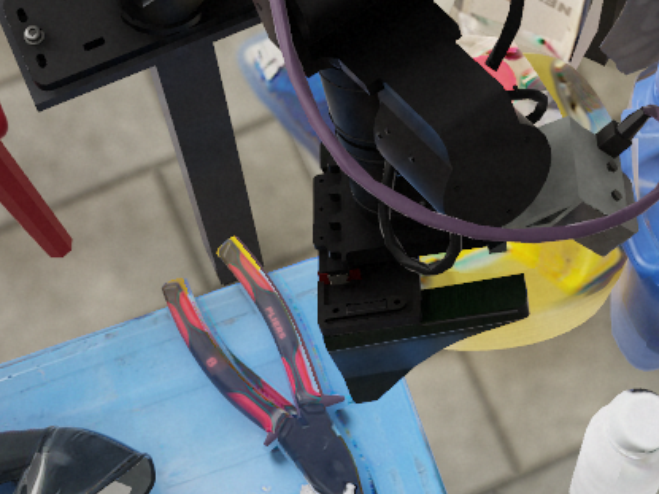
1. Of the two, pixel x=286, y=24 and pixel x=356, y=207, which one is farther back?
Pixel x=356, y=207.
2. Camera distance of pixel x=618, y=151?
~999mm.
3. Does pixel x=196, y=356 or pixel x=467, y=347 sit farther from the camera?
Pixel x=467, y=347.
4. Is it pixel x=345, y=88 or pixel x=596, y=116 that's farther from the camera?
Pixel x=596, y=116.
